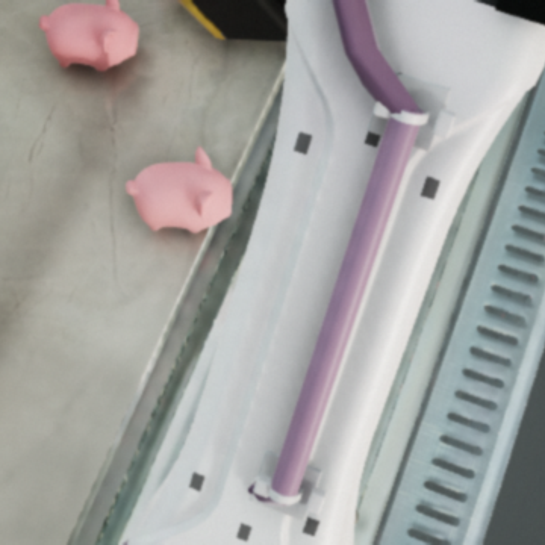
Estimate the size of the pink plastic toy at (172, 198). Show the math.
Actual size ≈ 4.2 cm
Endpoints: (139, 212), (225, 178)
Apparent size = √((225 - 139)² + (212 - 178)²) = 92 px
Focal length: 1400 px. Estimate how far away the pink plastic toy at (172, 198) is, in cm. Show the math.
Depth = focal length × actual size / apparent size = 1400 × 4.2 / 92 = 63.9 cm
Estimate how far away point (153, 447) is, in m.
0.635
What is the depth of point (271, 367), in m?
0.367
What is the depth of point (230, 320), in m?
0.371
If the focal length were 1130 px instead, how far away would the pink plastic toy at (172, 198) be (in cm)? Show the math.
Depth = focal length × actual size / apparent size = 1130 × 4.2 / 92 = 51.6 cm
